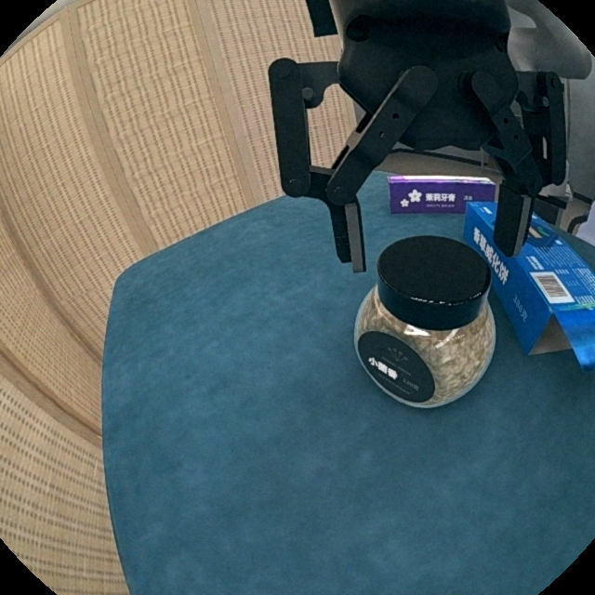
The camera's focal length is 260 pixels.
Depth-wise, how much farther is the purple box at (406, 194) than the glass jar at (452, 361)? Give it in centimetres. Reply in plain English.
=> 26.4 cm, approximately.
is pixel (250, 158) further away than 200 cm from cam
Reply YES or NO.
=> NO.
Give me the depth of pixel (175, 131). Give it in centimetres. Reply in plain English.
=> I'd estimate 68.3 cm.
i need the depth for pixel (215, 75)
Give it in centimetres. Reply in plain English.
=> Estimated at 62.6 cm.
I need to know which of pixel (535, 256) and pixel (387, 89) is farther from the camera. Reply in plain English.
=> Pixel (535, 256) is deeper.
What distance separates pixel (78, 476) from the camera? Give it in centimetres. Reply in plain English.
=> The depth is 36.7 cm.
